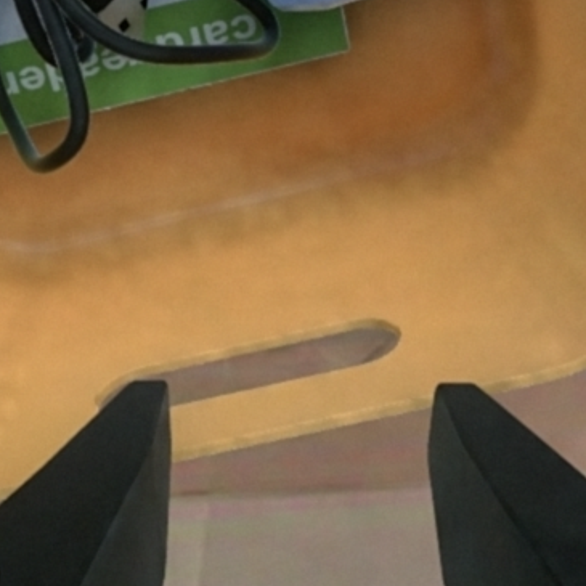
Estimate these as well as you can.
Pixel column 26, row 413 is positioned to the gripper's left.
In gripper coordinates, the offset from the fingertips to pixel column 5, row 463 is forty-one millimetres left, twenty-four millimetres down and twenty-five millimetres forward.
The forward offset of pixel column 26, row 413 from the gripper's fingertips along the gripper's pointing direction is thirty-eight millimetres.
